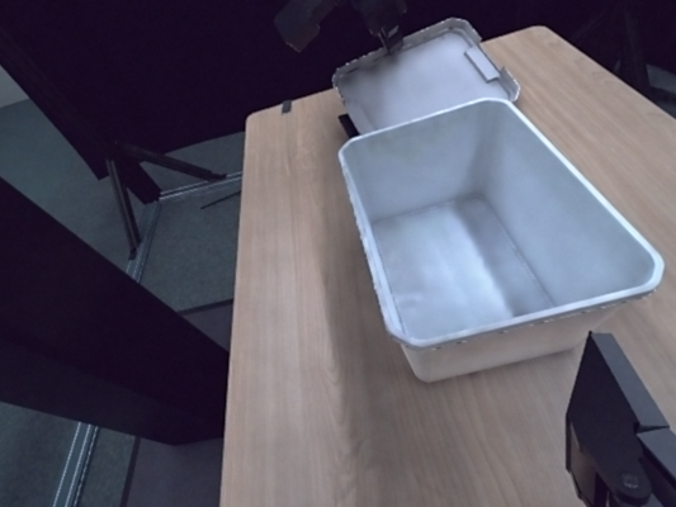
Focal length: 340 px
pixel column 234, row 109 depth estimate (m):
1.814
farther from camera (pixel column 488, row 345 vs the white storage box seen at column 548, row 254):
white storage box seen at column 548, row 254
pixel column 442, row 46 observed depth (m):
0.574
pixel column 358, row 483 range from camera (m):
0.289
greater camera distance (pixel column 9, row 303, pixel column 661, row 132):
pixel column 661, row 132
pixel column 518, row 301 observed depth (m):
0.347
